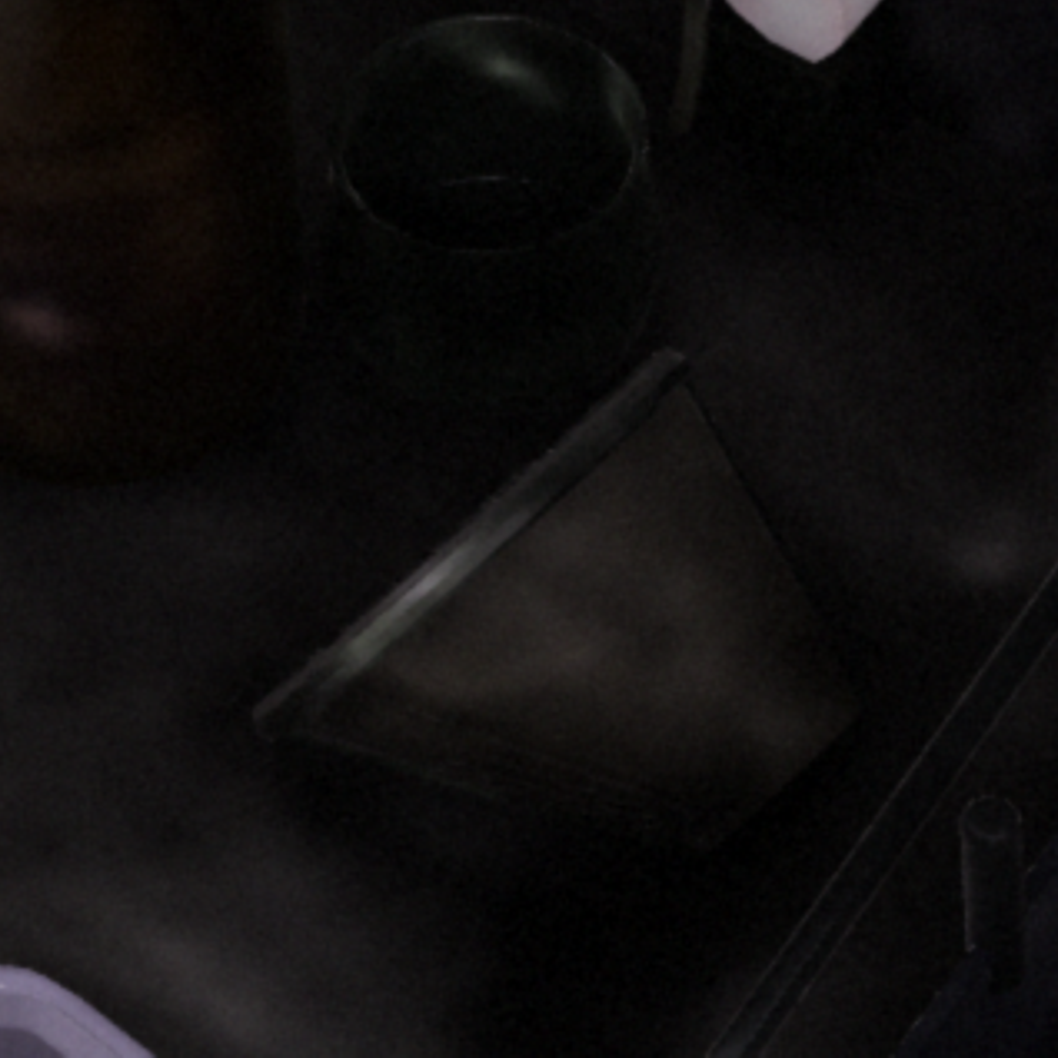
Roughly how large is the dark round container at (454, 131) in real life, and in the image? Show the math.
Physical size ≈ 9.2 cm
Edges: (492, 13), (492, 415)
Apparent size = 415 - 13 = 402 px
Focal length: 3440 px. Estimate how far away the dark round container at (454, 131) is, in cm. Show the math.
Distance = focal length × physical size / apparent size = 3440 × 9.2 / 402 = 78.7 cm
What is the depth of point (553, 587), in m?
0.668
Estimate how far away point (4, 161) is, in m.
0.675
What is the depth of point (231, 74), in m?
0.691
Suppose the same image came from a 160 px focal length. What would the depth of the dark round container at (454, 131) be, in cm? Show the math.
Distance = focal length × physical size / apparent size = 160 × 9.2 / 402 = 3.7 cm
